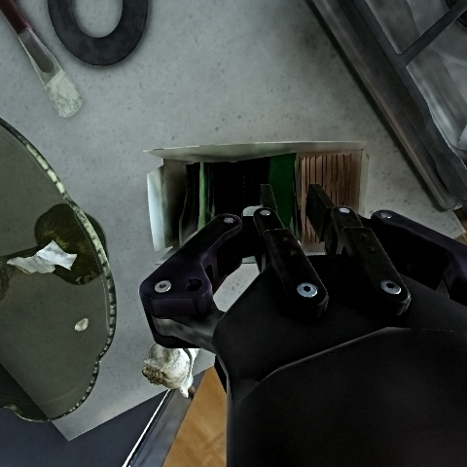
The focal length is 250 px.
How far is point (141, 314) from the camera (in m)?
0.352
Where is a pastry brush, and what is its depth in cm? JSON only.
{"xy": [53, 83], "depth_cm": 28.7}
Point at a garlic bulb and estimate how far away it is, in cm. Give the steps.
Location: (175, 368)
Edges: (143, 360), (188, 371)
Size in the image = √((188 − 143)² + (371 − 360)²) = 46 px
Physical size ≈ 5.1 cm
Depth = focal length × physical size / size in the image = 250 × 5.1 / 46 = 27.7 cm
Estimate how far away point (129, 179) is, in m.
0.308
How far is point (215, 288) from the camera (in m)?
0.114
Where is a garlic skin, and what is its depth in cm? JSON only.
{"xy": [36, 263], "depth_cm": 21.4}
